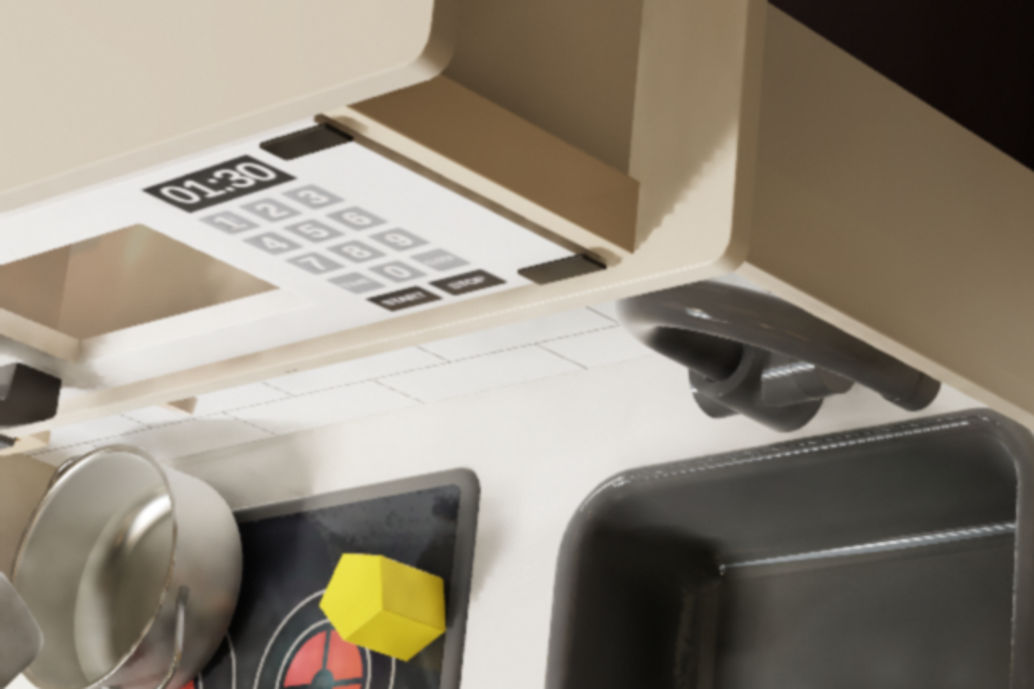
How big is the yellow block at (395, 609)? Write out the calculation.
Actual size ≈ 5.4 cm
Endpoints: (329, 585), (444, 628)
Size in the image = √((444 - 329)² + (628 - 585)²) = 123 px
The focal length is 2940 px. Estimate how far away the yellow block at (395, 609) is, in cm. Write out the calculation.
Depth = focal length · actual size / size in the image = 2940 · 5.4 / 123 = 129.1 cm
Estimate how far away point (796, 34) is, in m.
0.999
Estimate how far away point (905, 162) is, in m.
1.037
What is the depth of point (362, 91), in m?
0.804
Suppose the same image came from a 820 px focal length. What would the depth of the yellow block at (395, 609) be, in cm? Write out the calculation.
Depth = focal length · actual size / size in the image = 820 · 5.4 / 123 = 36.0 cm
